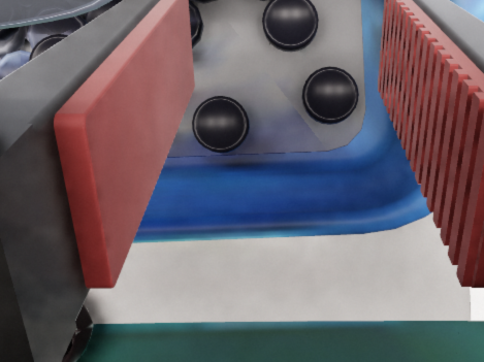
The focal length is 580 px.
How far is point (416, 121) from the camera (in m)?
0.090
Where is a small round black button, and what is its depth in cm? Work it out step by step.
Pixel: (287, 14)
Endpoints: (262, 22), (317, 22)
Apparent span = 317 − 262 = 55 px
True span ≈ 1.6 cm
Depth = focal length × true span / apparent span = 580 × 1.6 / 55 = 16.9 cm
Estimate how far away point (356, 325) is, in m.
0.178
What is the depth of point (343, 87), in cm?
17.0
